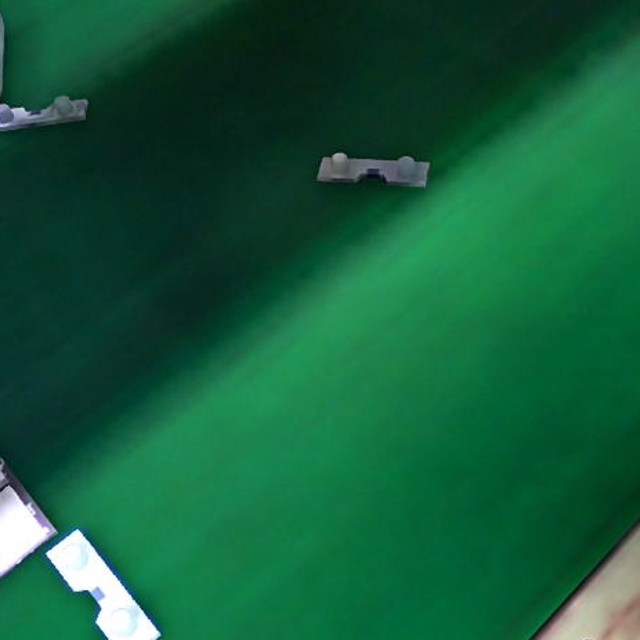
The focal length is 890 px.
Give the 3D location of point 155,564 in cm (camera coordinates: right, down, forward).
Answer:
(-4.6, 6.9, 25.7)

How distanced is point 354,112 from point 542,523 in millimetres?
182

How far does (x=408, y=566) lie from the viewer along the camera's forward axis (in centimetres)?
24.7

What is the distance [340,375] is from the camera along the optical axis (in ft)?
0.933

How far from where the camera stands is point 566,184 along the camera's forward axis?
318 mm

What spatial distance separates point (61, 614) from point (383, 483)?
9.6cm

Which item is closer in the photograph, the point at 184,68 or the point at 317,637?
the point at 317,637

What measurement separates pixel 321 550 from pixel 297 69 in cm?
20.9

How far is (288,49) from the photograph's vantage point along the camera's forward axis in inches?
14.99

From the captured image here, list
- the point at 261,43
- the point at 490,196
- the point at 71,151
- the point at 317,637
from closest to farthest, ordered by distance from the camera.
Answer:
the point at 317,637
the point at 490,196
the point at 71,151
the point at 261,43

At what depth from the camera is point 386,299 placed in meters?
0.299

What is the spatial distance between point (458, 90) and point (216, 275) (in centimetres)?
12.7

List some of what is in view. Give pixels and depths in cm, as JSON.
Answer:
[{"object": "small notched bar", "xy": [405, 173], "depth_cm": 32.3}]

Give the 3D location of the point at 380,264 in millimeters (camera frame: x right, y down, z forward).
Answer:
(21, -19, 308)

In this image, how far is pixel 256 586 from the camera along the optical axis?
9.81 inches

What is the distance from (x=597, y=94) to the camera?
34.2cm

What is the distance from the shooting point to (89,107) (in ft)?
1.227

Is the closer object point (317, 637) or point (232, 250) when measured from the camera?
point (317, 637)
